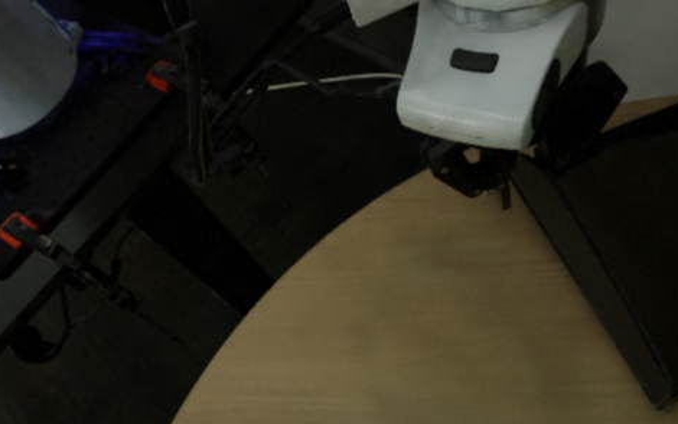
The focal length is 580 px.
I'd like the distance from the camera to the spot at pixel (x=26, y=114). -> 23.5 inches
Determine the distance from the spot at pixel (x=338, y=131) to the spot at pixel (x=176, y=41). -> 52.6 inches
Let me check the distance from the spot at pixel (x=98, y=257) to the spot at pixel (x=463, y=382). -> 52.2 inches
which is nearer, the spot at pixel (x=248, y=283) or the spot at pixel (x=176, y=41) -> the spot at pixel (x=176, y=41)
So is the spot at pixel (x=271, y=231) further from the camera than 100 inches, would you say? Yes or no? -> no
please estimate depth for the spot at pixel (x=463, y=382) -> 16.6 inches
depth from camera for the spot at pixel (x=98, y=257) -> 60.4 inches
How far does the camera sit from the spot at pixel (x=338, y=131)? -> 60.3 inches
